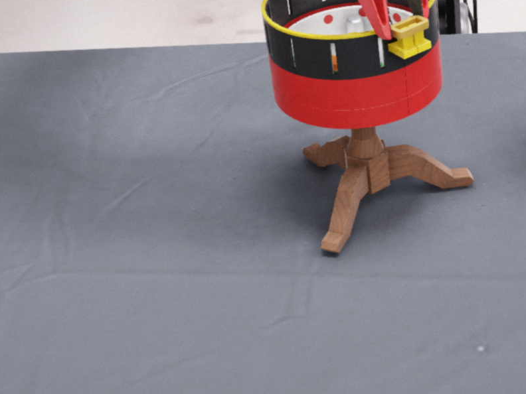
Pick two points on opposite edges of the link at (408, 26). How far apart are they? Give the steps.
True span ≈ 3.0 cm
Endpoints: (392, 33), (427, 19)
Span in the image = √((427 - 392)² + (33 - 19)²) = 38 px
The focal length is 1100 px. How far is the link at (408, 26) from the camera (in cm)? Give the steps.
Depth = focal length · true span / span in the image = 1100 · 3.0 / 38 = 86.8 cm
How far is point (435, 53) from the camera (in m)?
0.90
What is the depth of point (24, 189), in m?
1.11
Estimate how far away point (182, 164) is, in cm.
110.8
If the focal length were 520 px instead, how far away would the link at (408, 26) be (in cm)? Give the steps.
Depth = focal length · true span / span in the image = 520 · 3.0 / 38 = 41.1 cm
